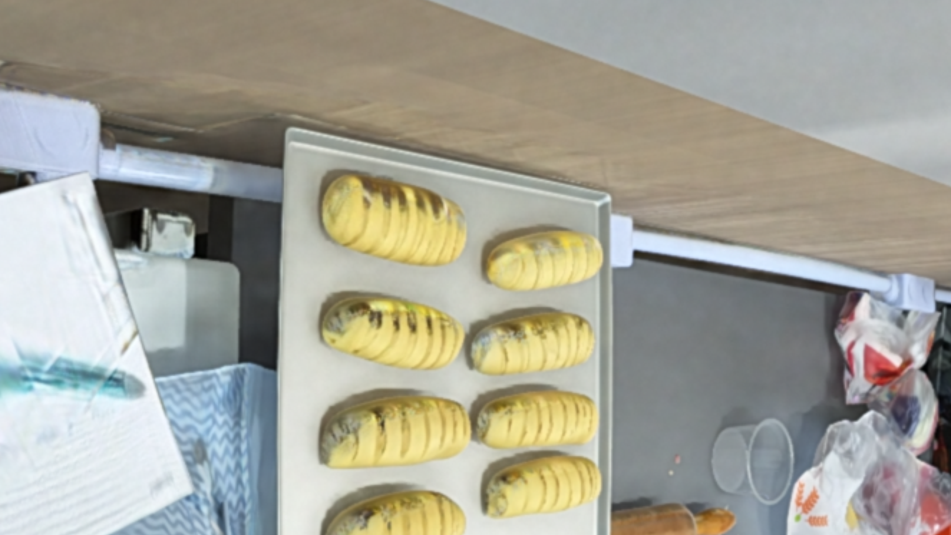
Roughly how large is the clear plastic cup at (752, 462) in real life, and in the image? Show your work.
Physical size ≈ 8.9 cm
Edges: (752, 424), (752, 497)
Apparent size = 497 - 424 = 73 px
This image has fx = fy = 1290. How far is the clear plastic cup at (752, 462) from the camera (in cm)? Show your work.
Depth = focal length · physical size / apparent size = 1290 · 8.9 / 73 = 157.3 cm
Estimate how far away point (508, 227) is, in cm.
110.3
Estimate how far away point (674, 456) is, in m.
1.532
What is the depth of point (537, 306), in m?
1.131
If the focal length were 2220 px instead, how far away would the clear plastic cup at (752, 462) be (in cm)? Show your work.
Depth = focal length · physical size / apparent size = 2220 · 8.9 / 73 = 270.7 cm
